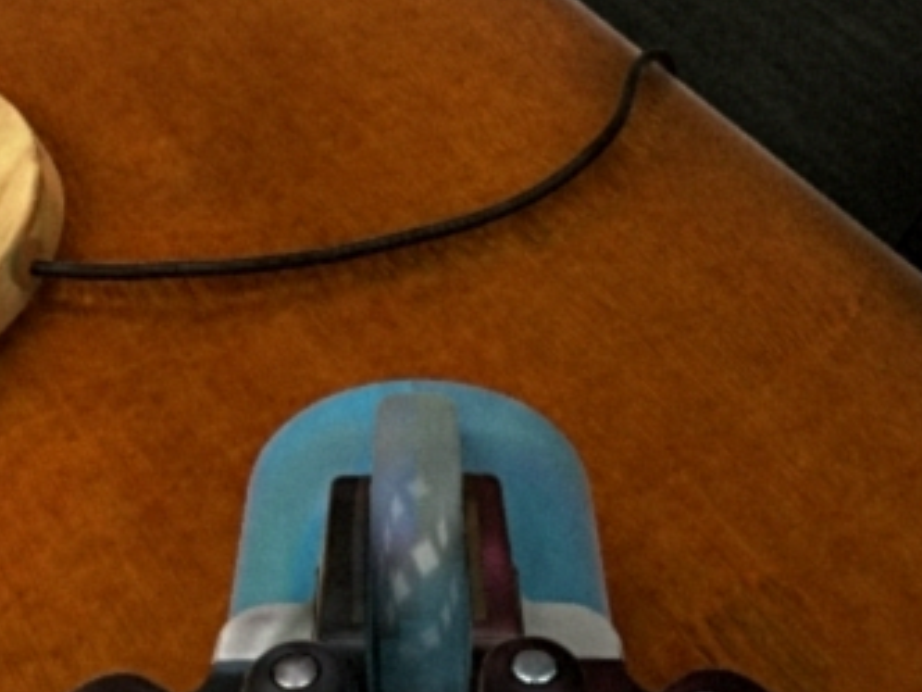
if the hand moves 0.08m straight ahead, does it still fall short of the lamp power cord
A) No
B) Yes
B

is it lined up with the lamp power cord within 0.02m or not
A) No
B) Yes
A

